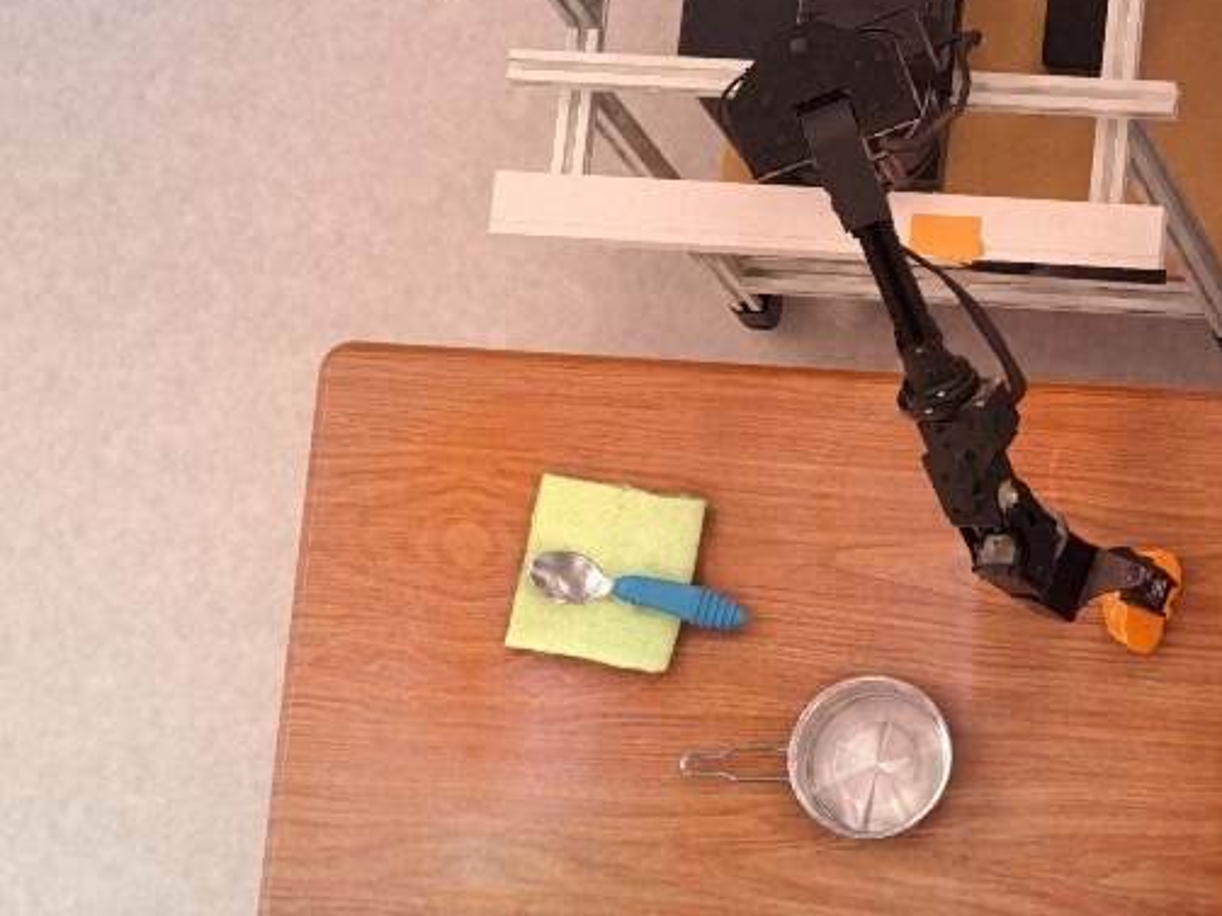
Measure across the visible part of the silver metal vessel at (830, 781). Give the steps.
True size ≈ 8.2 cm
Edge pixels: (799, 716), (856, 837)
Size in pixels = √((856 - 799)² + (837 - 716)²) = 134 px
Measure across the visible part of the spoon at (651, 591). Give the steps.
True size ≈ 13.3 cm
Edge pixels: (527, 570), (738, 606)
Size in pixels = √((738 - 527)² + (606 - 570)²) = 214 px
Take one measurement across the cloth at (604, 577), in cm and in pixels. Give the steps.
True size ≈ 11.0 cm
Edge pixels: (589, 658), (622, 483)
Size in pixels = √((622 - 589)² + (658 - 483)²) = 178 px
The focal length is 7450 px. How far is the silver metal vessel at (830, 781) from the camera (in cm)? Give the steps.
Depth = focal length · true size / size in pixels = 7450 · 8.2 / 134 = 455.9 cm
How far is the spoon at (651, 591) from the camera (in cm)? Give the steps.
Depth = focal length · true size / size in pixels = 7450 · 13.3 / 214 = 463.0 cm
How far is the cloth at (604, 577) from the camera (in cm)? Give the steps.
Depth = focal length · true size / size in pixels = 7450 · 11.0 / 178 = 460.4 cm
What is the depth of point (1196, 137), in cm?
505.5
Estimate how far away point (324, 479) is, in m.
4.598
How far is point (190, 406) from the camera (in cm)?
529.6
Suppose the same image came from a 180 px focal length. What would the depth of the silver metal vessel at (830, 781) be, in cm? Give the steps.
Depth = focal length · true size / size in pixels = 180 · 8.2 / 134 = 11.0 cm
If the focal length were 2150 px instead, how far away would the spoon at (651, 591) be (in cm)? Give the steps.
Depth = focal length · true size / size in pixels = 2150 · 13.3 / 214 = 133.6 cm
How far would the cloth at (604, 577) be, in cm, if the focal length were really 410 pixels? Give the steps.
Depth = focal length · true size / size in pixels = 410 · 11.0 / 178 = 25.3 cm
